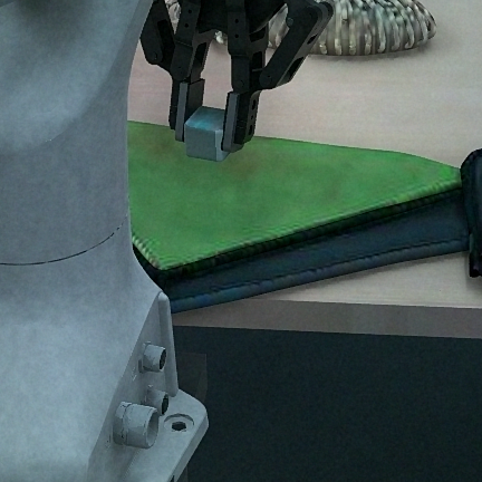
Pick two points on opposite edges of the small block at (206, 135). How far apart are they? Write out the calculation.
Actual size ~ 3.3 cm
Edge pixels: (206, 106), (206, 159)
Size in the image = 159 - 106 = 53 px
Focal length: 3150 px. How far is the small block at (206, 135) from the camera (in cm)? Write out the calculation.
Depth = focal length * actual size / size in the image = 3150 * 3.3 / 53 = 196.1 cm
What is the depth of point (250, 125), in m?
1.920
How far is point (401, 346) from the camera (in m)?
3.013
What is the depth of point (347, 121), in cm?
204.0
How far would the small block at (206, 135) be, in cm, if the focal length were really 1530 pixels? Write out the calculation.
Depth = focal length * actual size / size in the image = 1530 * 3.3 / 53 = 95.3 cm
